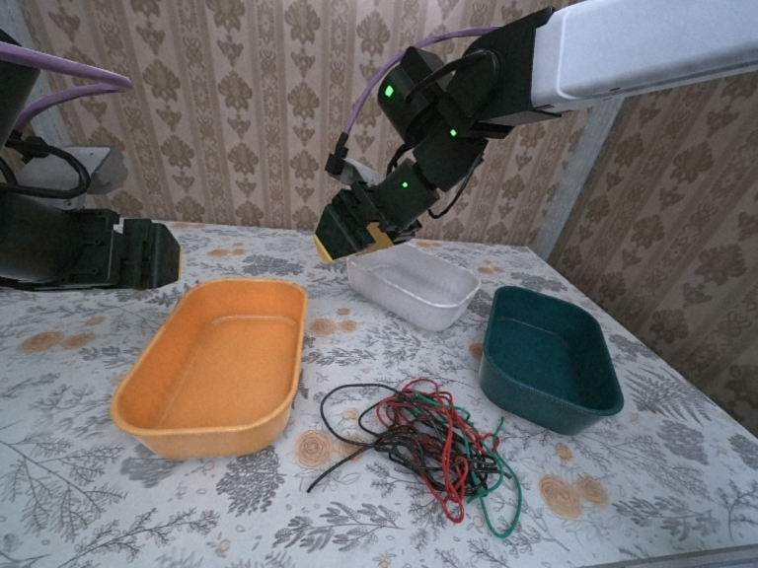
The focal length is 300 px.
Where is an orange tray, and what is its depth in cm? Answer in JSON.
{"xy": [226, 363], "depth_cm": 39.4}
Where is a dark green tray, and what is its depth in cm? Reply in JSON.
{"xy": [543, 382], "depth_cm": 43.8}
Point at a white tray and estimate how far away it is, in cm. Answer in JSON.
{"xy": [420, 285], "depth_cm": 62.7}
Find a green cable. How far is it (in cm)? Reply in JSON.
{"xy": [492, 488], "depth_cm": 27.9}
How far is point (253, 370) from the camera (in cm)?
39.0
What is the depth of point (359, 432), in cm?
34.0
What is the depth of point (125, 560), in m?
0.229
